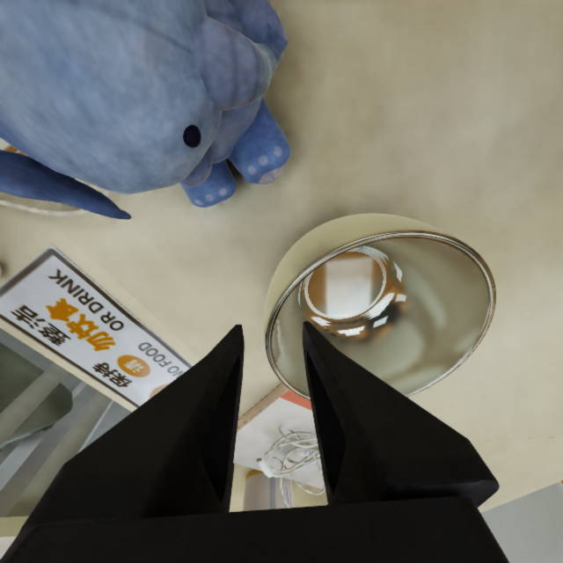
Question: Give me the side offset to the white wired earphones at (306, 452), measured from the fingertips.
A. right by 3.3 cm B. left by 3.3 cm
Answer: A. right by 3.3 cm

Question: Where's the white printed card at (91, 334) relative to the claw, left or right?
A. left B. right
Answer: A. left

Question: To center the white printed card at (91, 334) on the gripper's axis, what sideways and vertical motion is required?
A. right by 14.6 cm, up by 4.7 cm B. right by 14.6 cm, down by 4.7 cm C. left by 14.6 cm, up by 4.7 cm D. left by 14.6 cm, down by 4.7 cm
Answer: D. left by 14.6 cm, down by 4.7 cm

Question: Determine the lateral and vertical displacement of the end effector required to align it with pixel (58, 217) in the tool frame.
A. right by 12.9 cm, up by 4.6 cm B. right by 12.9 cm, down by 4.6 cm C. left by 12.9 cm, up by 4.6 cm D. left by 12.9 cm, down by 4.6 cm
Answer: C. left by 12.9 cm, up by 4.6 cm

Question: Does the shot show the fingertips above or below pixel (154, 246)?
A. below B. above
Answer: A. below

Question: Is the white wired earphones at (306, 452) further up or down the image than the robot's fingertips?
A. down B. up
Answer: A. down

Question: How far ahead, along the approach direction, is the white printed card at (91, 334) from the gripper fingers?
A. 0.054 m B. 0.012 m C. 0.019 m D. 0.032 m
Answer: A. 0.054 m

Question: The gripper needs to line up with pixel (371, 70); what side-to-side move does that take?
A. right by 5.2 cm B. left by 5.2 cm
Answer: A. right by 5.2 cm

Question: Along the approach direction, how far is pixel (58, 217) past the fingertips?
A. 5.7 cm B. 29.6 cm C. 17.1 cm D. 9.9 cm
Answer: A. 5.7 cm

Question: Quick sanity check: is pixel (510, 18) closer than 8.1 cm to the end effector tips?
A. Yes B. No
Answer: B. No

